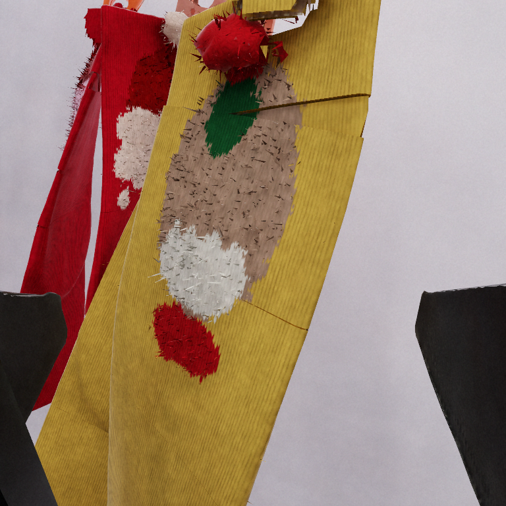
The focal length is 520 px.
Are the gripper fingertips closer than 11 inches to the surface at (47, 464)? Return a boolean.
True
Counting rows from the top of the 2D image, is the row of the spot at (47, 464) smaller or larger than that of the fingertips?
Larger
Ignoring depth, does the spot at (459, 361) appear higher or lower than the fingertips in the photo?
Lower
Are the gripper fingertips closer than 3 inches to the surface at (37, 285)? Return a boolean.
False
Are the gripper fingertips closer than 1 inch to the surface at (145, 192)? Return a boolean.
False
